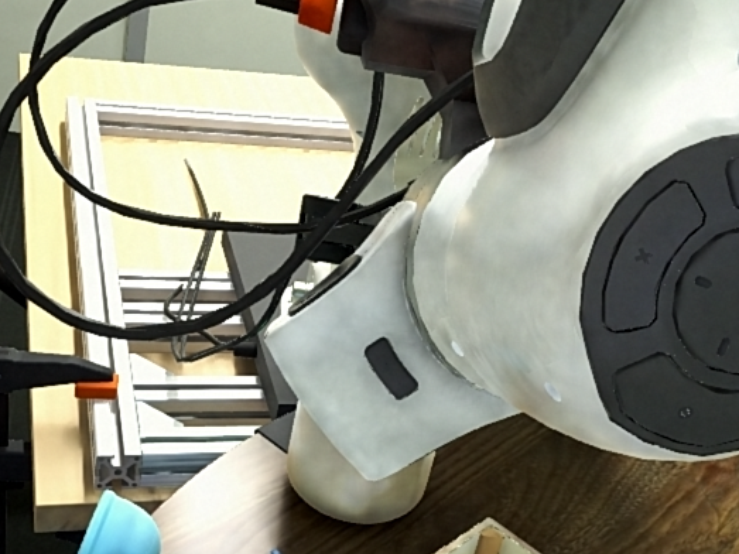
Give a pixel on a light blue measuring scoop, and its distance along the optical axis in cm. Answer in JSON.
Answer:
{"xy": [117, 539], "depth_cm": 50.1}

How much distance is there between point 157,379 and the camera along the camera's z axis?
3.504 feet

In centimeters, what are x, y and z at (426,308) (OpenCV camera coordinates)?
(1.7, 1.0, 35.3)

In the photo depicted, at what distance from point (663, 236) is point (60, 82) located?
1573 mm

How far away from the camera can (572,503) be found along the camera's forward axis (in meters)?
0.670

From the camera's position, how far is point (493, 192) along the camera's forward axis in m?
0.294

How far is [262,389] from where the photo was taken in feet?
3.600

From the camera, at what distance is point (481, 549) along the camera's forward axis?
0.543 meters

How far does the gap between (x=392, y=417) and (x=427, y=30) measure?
13.0cm

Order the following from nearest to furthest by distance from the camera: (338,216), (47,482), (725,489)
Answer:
(338,216), (725,489), (47,482)

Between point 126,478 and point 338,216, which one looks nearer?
point 338,216

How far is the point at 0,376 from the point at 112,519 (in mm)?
536

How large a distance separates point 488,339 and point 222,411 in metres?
0.820

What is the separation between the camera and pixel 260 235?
50.47 inches

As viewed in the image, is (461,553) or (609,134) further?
(461,553)

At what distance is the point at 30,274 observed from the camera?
4.102ft

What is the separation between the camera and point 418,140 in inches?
22.75

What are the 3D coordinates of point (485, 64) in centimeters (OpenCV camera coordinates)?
(3.0, -5.6, 30.6)
